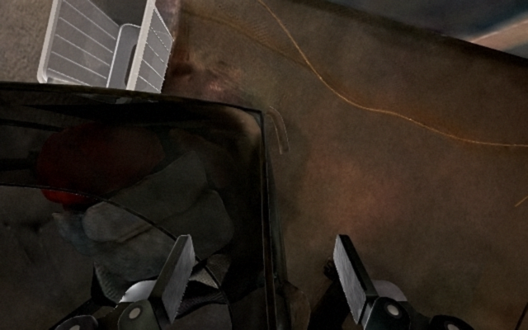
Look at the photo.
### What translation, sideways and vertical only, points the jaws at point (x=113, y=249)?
Left: 222 millimeters / down: 144 millimeters

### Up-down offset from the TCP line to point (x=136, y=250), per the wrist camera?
Down: 148 millimeters

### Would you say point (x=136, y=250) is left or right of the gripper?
Left

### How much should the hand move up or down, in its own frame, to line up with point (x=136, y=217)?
Down: 98 millimeters

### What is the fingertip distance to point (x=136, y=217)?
Approx. 244 millimeters

